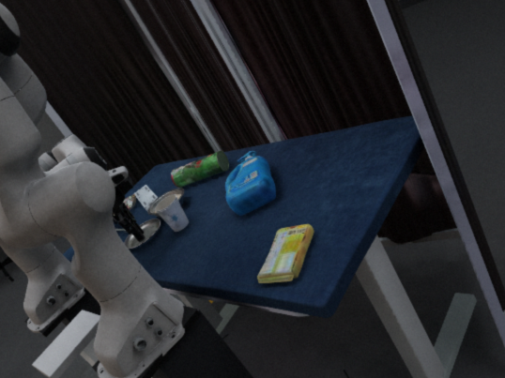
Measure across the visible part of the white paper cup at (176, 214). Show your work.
Real size: about 10.5 cm
Edges: (162, 199), (186, 225)
Size in the image = sqrt((186 - 162)^2 + (225 - 199)^2) = 35 px
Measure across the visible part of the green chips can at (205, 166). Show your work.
Real size: about 20.0 cm
Edges: (173, 180), (227, 158)
Size in the image = sqrt((227 - 173)^2 + (180 - 158)^2) = 58 px
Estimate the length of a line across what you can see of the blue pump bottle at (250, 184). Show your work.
Real size: about 12.8 cm
Edges: (226, 196), (271, 174)
Size in the image = sqrt((271 - 226)^2 + (196 - 174)^2) = 50 px
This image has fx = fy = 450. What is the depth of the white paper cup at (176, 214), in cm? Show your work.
Depth = focal length * real size / size in the image = 450 * 10.5 / 35 = 135.0 cm
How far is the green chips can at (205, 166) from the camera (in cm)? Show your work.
Depth = focal length * real size / size in the image = 450 * 20.0 / 58 = 155.2 cm
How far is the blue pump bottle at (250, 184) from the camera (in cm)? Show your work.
Depth = focal length * real size / size in the image = 450 * 12.8 / 50 = 115.2 cm
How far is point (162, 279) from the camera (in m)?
1.12
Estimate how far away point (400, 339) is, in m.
1.15
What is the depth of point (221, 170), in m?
1.42
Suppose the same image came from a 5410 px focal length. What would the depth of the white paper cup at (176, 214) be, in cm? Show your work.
Depth = focal length * real size / size in the image = 5410 * 10.5 / 35 = 1623.0 cm
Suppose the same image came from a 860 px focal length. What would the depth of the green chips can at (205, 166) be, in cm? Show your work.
Depth = focal length * real size / size in the image = 860 * 20.0 / 58 = 296.6 cm
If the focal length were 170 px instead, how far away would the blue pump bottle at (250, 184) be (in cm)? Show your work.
Depth = focal length * real size / size in the image = 170 * 12.8 / 50 = 43.5 cm
